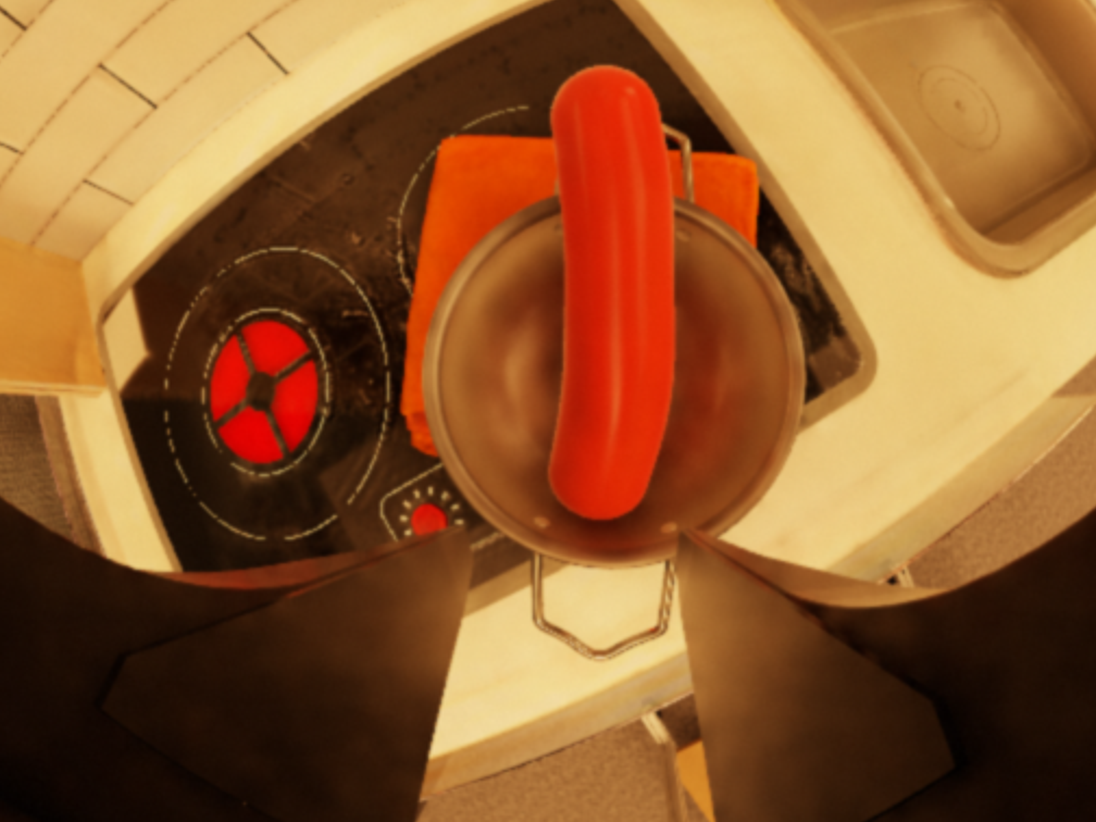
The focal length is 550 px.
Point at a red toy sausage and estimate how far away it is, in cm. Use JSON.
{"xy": [638, 183], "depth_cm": 11.1}
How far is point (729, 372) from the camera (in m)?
0.157
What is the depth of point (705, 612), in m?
0.085
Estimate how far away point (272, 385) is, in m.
0.172
